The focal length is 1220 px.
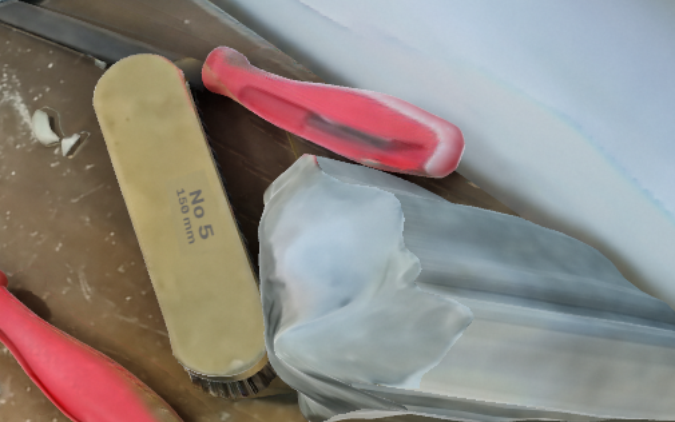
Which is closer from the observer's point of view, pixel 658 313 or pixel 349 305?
pixel 349 305

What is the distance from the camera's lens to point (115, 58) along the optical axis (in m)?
0.547

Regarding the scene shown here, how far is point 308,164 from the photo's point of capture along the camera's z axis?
48.4 cm

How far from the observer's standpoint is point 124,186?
19.62 inches

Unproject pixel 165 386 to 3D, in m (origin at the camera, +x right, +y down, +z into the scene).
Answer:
(-0.071, 0.072, 0.501)

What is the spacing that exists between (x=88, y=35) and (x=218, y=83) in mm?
71

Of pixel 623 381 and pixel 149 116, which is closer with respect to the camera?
pixel 623 381

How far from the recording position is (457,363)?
40.5 centimetres

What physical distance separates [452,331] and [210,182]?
13.8 cm

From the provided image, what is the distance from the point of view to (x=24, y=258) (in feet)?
1.728

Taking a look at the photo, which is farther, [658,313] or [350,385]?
[658,313]

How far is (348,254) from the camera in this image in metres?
0.442

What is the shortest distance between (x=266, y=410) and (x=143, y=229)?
0.292ft

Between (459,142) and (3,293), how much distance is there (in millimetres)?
199

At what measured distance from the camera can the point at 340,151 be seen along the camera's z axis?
515mm

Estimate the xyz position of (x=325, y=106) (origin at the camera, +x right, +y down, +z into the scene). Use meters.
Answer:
(-0.005, -0.044, 0.513)

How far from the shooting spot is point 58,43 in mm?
557

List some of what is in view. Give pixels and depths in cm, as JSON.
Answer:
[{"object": "wooden brush", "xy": [210, 337], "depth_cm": 47.3}, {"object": "grey stone", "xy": [342, 303], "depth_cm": 43.1}]
